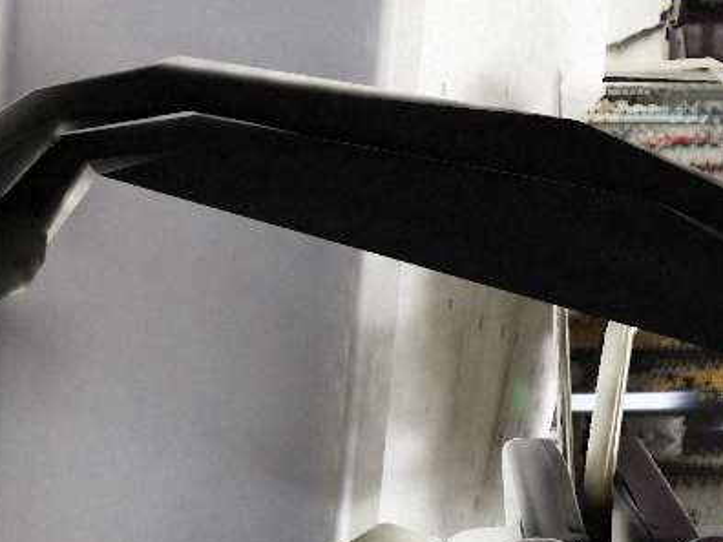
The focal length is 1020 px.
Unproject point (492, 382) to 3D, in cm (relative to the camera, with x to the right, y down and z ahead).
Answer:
(3.1, 2.6, 24.1)

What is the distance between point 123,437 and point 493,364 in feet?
0.32

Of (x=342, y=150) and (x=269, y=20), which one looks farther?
(x=269, y=20)

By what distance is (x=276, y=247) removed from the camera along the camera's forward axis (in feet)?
0.54

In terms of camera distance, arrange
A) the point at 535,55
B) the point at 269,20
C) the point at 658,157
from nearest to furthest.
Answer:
the point at 658,157 → the point at 269,20 → the point at 535,55

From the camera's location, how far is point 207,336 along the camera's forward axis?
0.17 metres

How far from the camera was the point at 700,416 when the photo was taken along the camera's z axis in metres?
0.17

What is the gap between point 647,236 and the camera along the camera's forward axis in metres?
0.04

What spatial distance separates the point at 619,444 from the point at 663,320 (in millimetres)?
119

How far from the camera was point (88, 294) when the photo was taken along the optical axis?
0.575 ft

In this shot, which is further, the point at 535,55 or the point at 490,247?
the point at 535,55

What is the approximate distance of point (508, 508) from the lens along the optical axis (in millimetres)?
159

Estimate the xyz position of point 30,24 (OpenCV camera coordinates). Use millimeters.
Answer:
(-56, -42, 177)

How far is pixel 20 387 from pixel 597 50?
0.688ft

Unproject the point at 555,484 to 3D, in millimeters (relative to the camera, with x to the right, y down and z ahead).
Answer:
(28, 31, 145)

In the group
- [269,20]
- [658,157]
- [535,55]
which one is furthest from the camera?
[535,55]

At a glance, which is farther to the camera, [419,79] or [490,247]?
[419,79]

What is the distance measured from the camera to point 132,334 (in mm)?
173

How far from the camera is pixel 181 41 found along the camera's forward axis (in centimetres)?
17.0

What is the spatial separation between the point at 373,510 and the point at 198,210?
0.06m

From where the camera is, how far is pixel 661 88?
20.7cm

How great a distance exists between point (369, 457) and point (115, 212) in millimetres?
59
